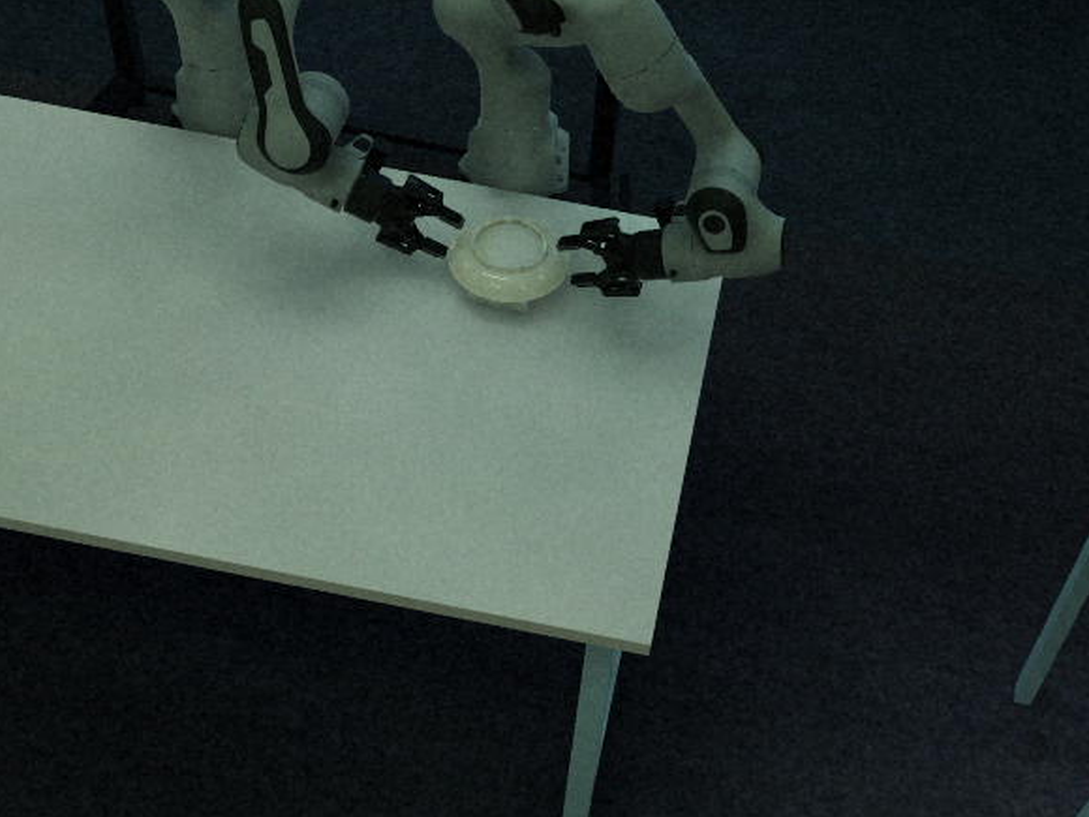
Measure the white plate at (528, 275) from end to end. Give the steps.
Physical size ≈ 18.0 cm
Endpoints: (449, 259), (568, 259)
Apparent size = 568 - 449 = 119 px
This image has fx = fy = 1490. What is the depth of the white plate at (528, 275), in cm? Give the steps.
Distance = focal length × physical size / apparent size = 1490 × 18.0 / 119 = 225.4 cm
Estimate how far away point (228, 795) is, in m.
2.502
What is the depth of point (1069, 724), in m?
2.766
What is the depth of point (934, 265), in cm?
358.6
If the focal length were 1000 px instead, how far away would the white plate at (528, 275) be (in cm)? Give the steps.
Distance = focal length × physical size / apparent size = 1000 × 18.0 / 119 = 151.3 cm
